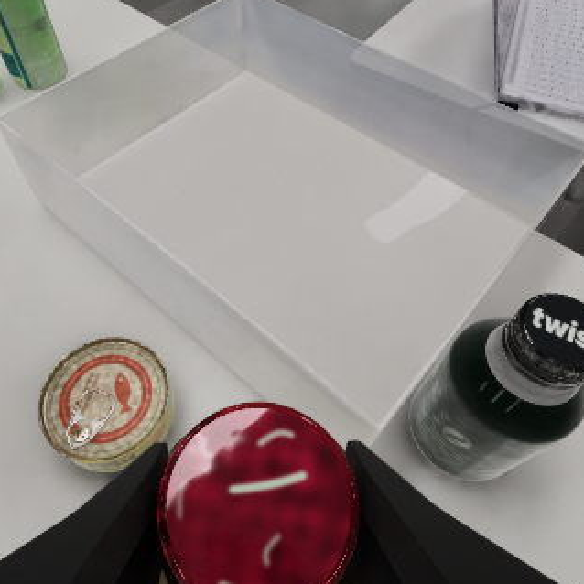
Find the distance between the black bottle located at 491,403 and the camera. Answer: roughly 23.1 centimetres
How far is the point at 6,77 from me, looking through this camera? Answer: roughly 49.1 centimetres
Estimate how far from the lens the white bin located at 286,233 is. Answer: roughly 39.6 centimetres
what is distance of the point at 116,321 to the camera Answer: roughly 34.5 centimetres
Check: the point at 54,275 nearer than 16 centimetres to camera? Answer: no
